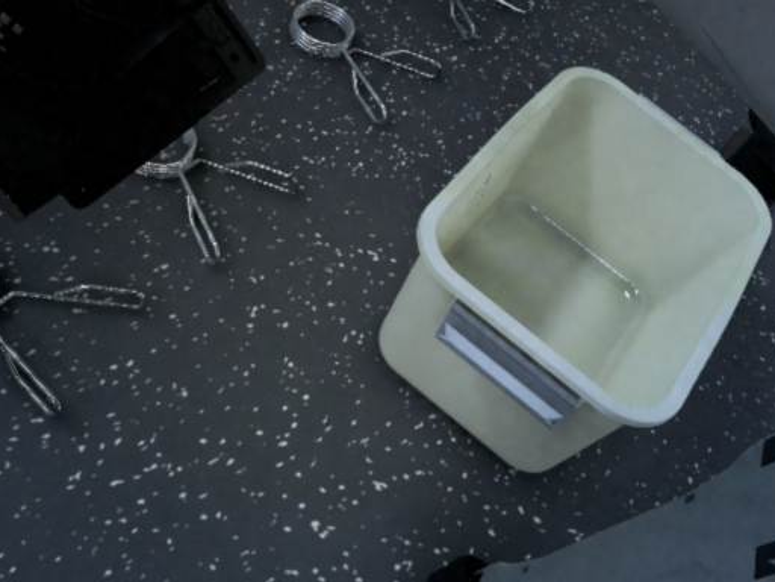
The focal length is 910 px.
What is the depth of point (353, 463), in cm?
62.5
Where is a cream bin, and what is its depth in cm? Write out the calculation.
Pixel: (489, 303)
Edge pixels: (454, 178), (697, 377)
Apparent size = √((697 − 454)² + (377 − 178)²) = 314 px
True size ≈ 19.9 cm
Depth = focal length × true size ÷ apparent size = 910 × 19.9 ÷ 314 = 57.7 cm
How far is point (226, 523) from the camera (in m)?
0.572
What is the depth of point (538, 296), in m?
0.761
